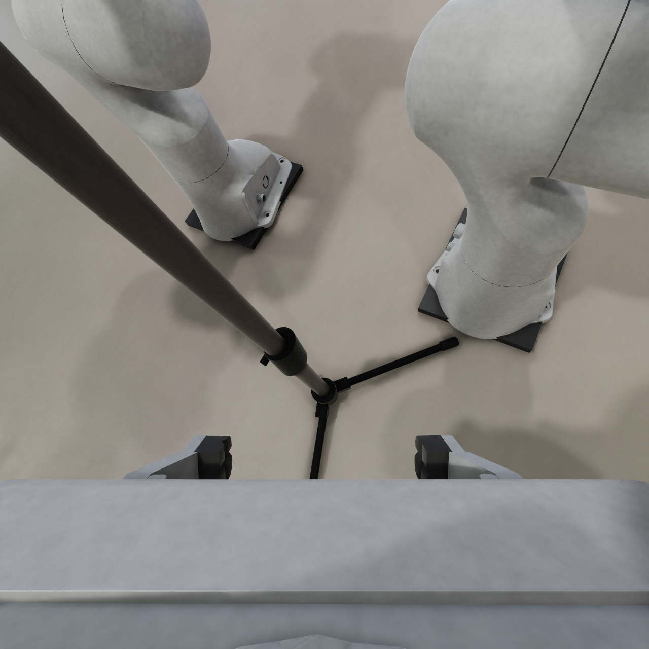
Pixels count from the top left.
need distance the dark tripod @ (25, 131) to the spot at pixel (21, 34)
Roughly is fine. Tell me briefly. Looks like 170 centimeters.
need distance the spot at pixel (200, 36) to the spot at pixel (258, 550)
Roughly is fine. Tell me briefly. Looks like 48 centimeters.
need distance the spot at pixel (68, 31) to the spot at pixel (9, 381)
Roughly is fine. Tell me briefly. Looks like 63 centimeters.
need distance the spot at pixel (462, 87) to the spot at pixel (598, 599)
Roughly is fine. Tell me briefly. Looks like 28 centimeters.
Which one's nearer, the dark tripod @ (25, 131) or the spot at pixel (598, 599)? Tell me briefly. The spot at pixel (598, 599) is the nearer one.
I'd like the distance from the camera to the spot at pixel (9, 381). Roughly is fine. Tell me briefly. Roughly 70 centimeters.
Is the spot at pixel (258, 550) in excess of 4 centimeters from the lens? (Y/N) Y
